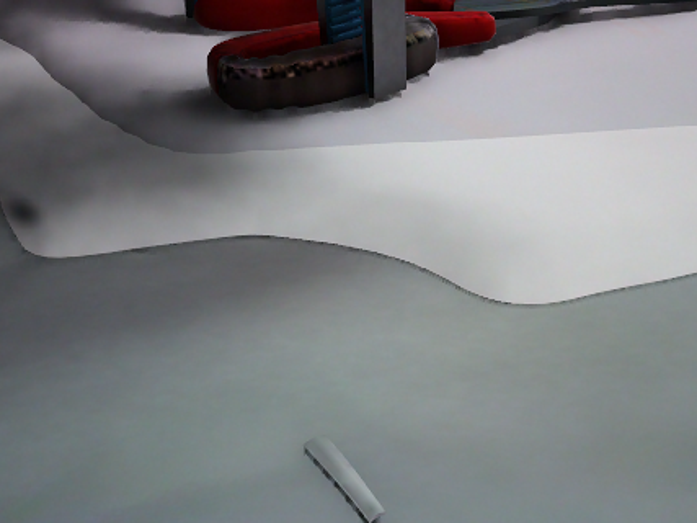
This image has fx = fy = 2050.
depth order the surface at (588, 272) vs the small white scrap near (368, 507) - farther - The surface at (588, 272).
measured distance the surface at (624, 244) to the small white scrap near (368, 507) - 7.2 in.
depth to the flat white cloth near (508, 231) - 27.4 in.
the surface at (683, 244) depth estimate - 27.0 in.
farther item, the surface at (624, 244) vs the surface at (560, 25) - The surface at (560, 25).
the surface at (123, 227) observed depth - 28.8 in.
camera-to-surface at (5, 144) distance - 32.3 in.
